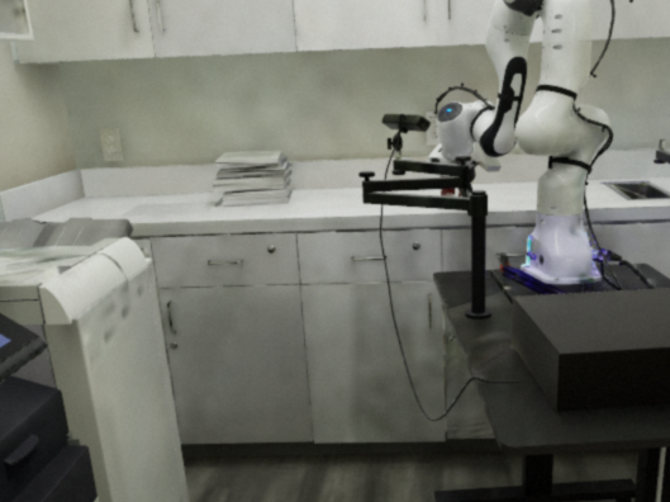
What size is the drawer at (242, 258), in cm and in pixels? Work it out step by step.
True size ≈ 45.2 cm
Endpoints: (154, 262), (298, 257)
Size in pixels = √((298 - 154)² + (262 - 257)²) = 144 px
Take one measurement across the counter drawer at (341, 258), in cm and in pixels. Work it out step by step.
True size ≈ 16.2 cm
Endpoints: (341, 230), (342, 282)
Size in pixels = √((342 - 341)² + (282 - 230)²) = 52 px
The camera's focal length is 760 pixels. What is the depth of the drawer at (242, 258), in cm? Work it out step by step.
Distance from the camera = focal length × true size / size in pixels = 760 × 45.2 / 144 = 238.6 cm
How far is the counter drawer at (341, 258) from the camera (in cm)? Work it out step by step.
Distance from the camera = focal length × true size / size in pixels = 760 × 16.2 / 52 = 236.8 cm
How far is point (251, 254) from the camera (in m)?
2.35
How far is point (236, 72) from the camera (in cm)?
274.9
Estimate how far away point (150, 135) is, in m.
2.83
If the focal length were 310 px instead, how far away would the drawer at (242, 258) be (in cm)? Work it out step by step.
Distance from the camera = focal length × true size / size in pixels = 310 × 45.2 / 144 = 97.3 cm
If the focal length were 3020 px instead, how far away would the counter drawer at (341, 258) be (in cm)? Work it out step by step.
Distance from the camera = focal length × true size / size in pixels = 3020 × 16.2 / 52 = 940.8 cm
